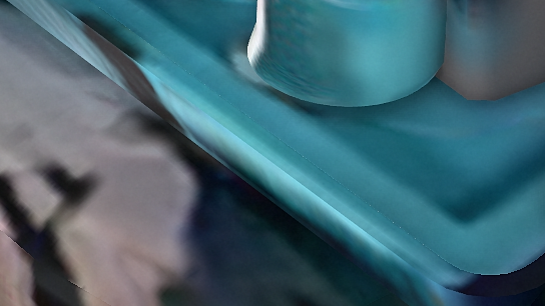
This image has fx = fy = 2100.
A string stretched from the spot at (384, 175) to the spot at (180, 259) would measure 7 cm.
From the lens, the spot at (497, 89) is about 63 cm away.
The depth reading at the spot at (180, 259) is 64 cm.
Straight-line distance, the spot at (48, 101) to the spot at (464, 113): 14 cm.
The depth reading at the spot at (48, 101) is 69 cm.
